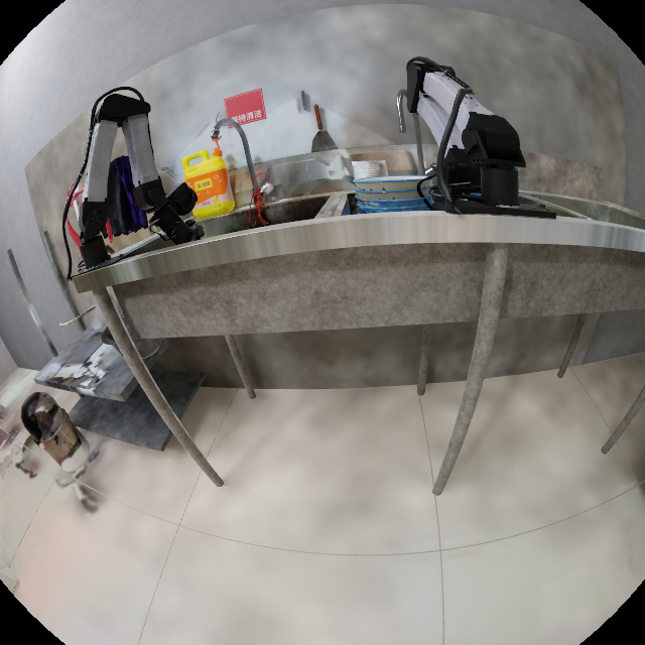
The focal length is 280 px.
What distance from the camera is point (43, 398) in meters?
0.87

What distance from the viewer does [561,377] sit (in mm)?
1098

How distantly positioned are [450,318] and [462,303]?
0.122 feet

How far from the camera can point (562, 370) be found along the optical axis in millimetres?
1080

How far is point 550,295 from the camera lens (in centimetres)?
44.6

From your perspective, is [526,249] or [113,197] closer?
[526,249]

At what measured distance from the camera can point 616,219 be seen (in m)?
0.59

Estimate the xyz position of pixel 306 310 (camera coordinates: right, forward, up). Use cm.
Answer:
(-2.9, 53.0, 2.2)

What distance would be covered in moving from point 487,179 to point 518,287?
22.7cm

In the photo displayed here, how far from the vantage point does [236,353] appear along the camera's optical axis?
1224mm

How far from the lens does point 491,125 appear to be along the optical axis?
29.6cm

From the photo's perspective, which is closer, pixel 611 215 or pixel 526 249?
pixel 526 249

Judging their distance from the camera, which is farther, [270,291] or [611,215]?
[611,215]

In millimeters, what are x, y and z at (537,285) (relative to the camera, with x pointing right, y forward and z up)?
(420, 441, 72)

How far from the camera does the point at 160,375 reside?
4.673 feet

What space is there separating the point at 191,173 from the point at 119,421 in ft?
3.96

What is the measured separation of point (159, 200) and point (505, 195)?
70.1 centimetres
